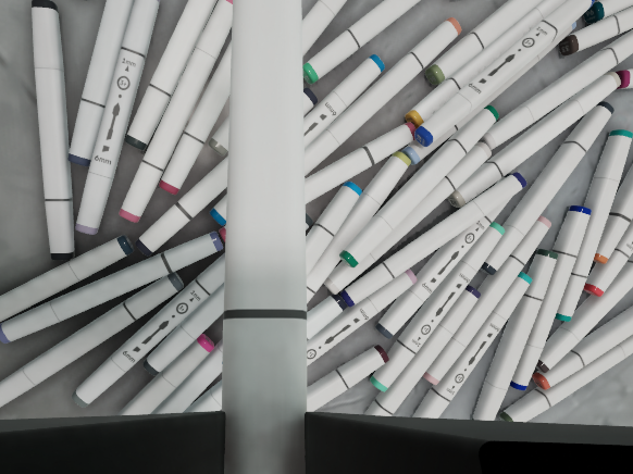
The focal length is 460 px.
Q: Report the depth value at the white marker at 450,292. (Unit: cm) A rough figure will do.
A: 35cm
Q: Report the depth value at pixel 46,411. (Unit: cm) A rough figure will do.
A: 30cm
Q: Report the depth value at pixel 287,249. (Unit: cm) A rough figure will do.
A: 8cm
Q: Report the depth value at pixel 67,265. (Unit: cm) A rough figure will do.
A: 28cm
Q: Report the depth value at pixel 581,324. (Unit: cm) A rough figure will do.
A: 38cm
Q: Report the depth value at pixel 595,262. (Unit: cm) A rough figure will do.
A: 40cm
